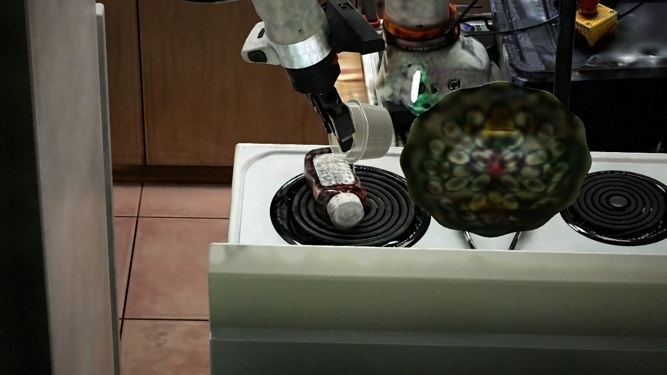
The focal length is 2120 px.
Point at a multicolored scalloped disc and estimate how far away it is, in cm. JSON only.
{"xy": [481, 147], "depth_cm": 253.4}
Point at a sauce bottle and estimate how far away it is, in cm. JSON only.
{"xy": [329, 179], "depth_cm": 322.2}
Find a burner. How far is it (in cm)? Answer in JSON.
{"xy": [350, 241], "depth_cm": 318.1}
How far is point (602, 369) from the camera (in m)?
2.815
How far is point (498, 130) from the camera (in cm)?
252.0
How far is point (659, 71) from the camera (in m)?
3.513
